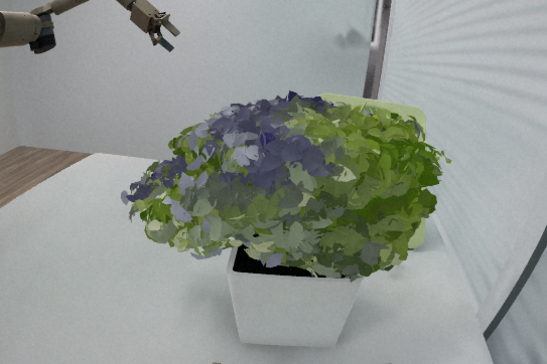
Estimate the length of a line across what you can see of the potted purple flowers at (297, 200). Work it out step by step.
True size ≈ 13.0 cm
Opposite edges: (226, 266), (394, 112)
Size in pixels = √((394 - 226)² + (266 - 112)²) = 228 px
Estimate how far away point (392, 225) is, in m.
0.141
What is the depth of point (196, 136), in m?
0.154
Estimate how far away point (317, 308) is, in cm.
16.8
